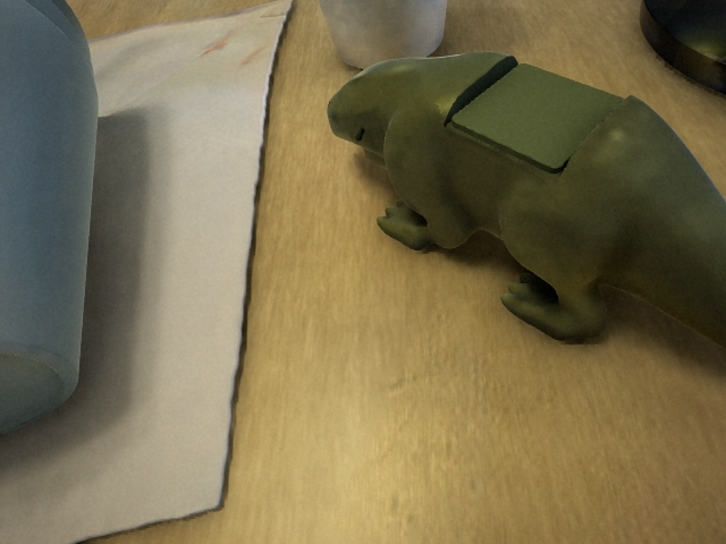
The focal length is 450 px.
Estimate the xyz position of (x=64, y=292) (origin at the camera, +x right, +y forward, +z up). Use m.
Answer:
(-0.081, 0.125, -0.006)

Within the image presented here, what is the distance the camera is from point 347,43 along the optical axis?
21.3 centimetres

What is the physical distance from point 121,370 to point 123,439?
0.073ft

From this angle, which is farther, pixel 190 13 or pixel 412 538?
pixel 190 13

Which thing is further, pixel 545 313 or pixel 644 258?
pixel 545 313

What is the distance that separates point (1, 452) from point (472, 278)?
5.82 inches

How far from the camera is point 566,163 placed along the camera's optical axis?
3.79 inches

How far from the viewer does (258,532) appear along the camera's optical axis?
0.367 feet

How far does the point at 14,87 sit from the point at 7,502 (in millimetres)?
118

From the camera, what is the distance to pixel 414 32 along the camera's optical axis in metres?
0.204

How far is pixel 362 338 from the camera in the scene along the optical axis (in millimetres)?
138

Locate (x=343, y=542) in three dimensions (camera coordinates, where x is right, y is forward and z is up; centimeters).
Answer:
(-0.5, 10.7, -6.5)

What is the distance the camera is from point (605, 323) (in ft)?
0.390

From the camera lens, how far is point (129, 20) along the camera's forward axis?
0.985 feet

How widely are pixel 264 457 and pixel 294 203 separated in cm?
9.5

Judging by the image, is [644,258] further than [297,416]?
No

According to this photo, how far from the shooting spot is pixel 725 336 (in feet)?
0.323
